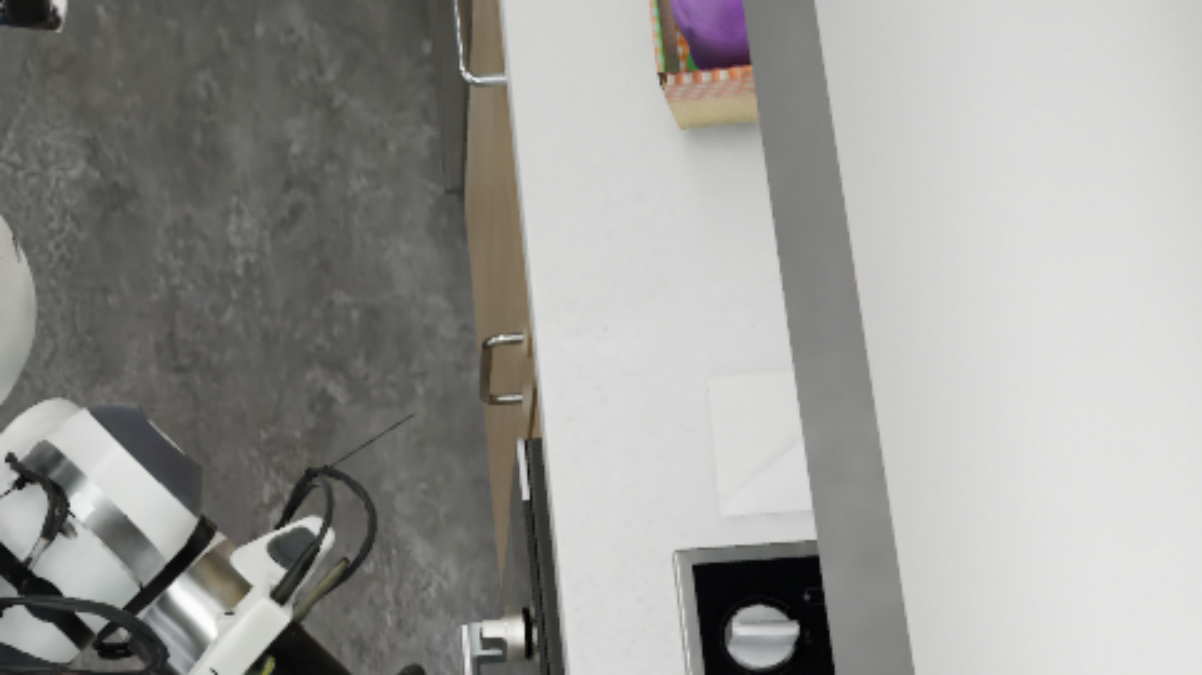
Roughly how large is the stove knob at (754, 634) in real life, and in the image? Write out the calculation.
Actual span ≈ 4.2 cm
Opposite edges: (729, 622), (791, 653)
Apparent span = sqrt((791 - 729)^2 + (653 - 622)^2) = 69 px
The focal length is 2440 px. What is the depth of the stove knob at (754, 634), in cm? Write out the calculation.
Distance = focal length * actual span / apparent span = 2440 * 4.2 / 69 = 148.5 cm
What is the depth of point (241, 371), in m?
2.451
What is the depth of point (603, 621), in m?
1.435
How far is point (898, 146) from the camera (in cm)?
75.7
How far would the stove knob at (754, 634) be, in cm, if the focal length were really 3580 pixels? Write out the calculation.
Distance = focal length * actual span / apparent span = 3580 * 4.2 / 69 = 217.9 cm
